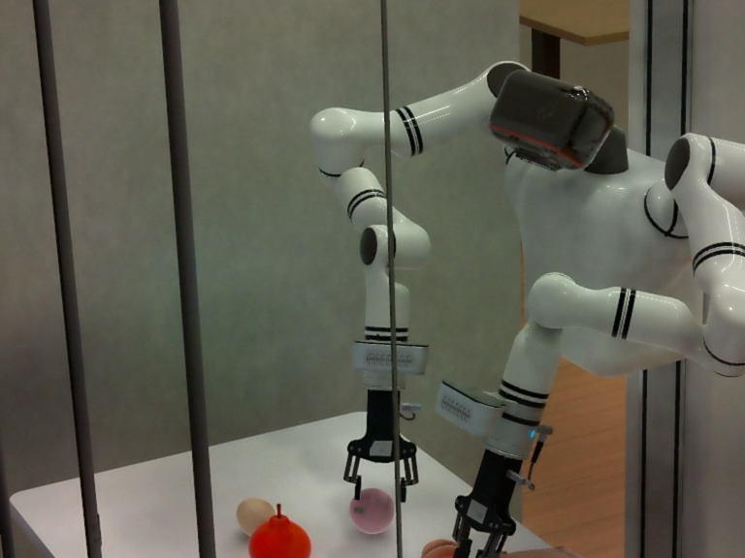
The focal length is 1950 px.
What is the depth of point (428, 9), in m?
3.458
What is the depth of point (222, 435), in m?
3.516
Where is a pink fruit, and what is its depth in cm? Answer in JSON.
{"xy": [381, 510], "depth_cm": 268.7}
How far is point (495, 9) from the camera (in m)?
3.522
